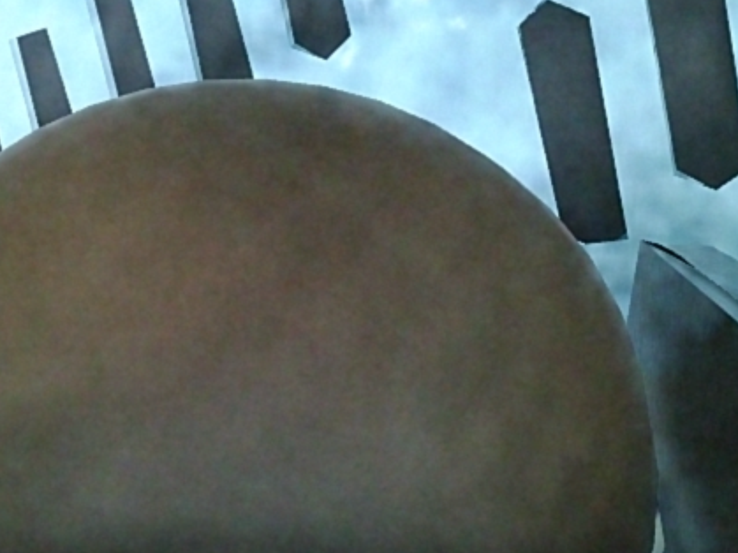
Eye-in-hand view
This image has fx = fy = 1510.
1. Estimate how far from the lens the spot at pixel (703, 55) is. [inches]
7.6 in
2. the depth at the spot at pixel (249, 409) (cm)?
9.9 cm
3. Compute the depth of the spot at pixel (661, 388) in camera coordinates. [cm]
12.5 cm
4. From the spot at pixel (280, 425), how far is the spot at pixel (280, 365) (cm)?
0.4 cm
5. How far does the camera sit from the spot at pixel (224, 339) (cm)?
10.2 cm
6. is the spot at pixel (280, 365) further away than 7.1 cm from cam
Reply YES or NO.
YES
